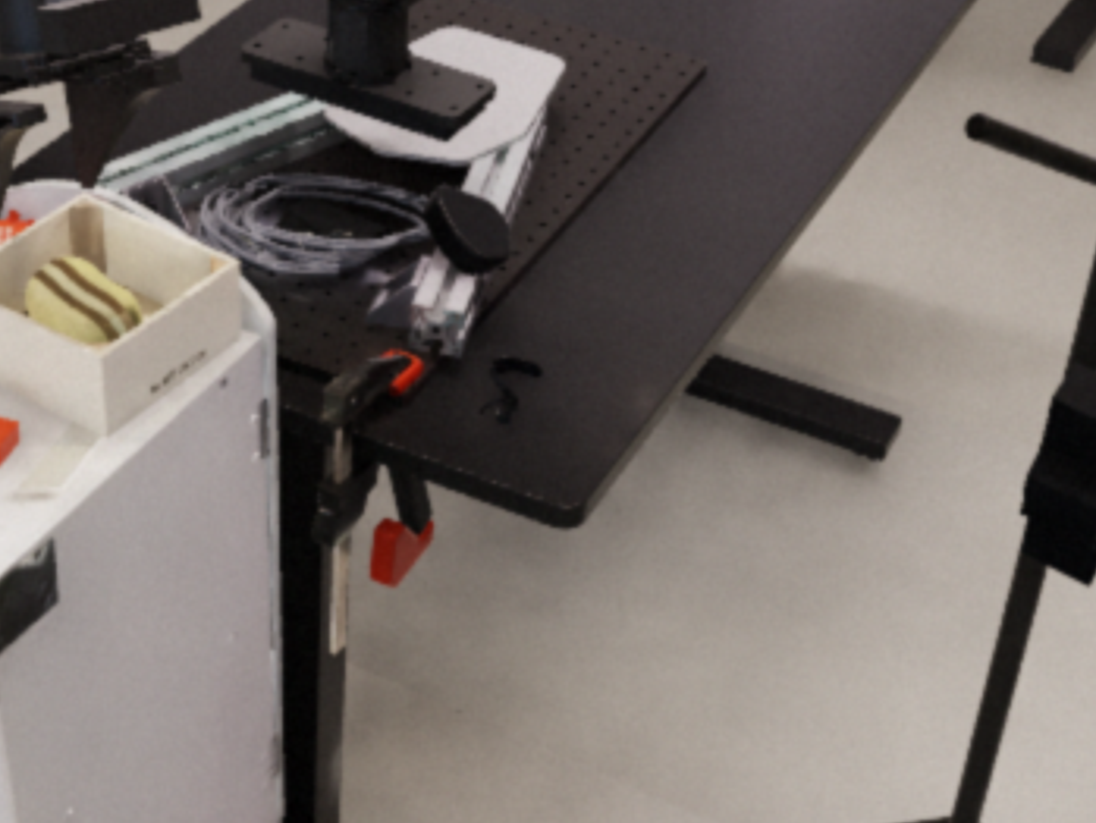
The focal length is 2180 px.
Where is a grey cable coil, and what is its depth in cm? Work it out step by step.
Location: (447, 212)
Edges: (198, 224), (508, 224)
Size in pixels = 508 - 198 = 310 px
Real size ≈ 24.7 cm
Depth = focal length * real size / size in pixels = 2180 * 24.7 / 310 = 173.7 cm
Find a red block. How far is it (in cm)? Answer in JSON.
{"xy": [4, 435], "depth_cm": 130.3}
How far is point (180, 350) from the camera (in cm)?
136.2
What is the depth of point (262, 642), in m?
1.572
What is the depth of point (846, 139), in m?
1.927
